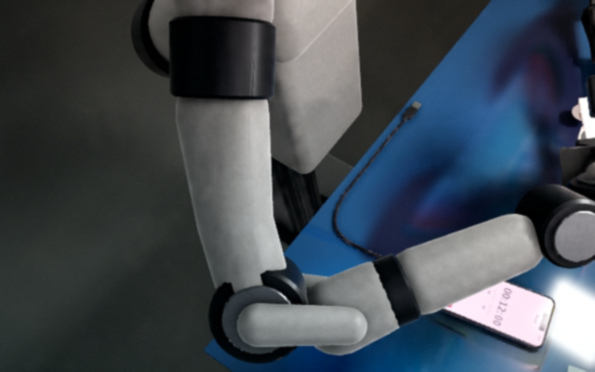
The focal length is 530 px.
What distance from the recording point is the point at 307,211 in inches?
48.73

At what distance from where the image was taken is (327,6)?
0.58 m

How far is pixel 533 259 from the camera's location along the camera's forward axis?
1.514ft

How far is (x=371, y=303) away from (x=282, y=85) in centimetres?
31.5

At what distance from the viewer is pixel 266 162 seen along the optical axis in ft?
1.47

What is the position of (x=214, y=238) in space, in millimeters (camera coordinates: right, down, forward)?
(-70, 44, 446)

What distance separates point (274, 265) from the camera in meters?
0.46

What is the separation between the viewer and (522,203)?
49.5 cm

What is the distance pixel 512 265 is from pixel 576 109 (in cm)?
42.3

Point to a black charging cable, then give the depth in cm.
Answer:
[410,113], 84.1 cm

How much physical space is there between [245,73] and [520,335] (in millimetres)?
480

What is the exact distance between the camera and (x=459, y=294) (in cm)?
46.5

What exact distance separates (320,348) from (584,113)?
1.595ft

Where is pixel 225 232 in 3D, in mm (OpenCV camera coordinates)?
(-60, 38, 441)

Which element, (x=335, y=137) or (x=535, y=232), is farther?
(x=335, y=137)

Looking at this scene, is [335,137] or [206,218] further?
[335,137]

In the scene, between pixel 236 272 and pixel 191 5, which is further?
pixel 236 272

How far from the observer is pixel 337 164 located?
147.2 cm
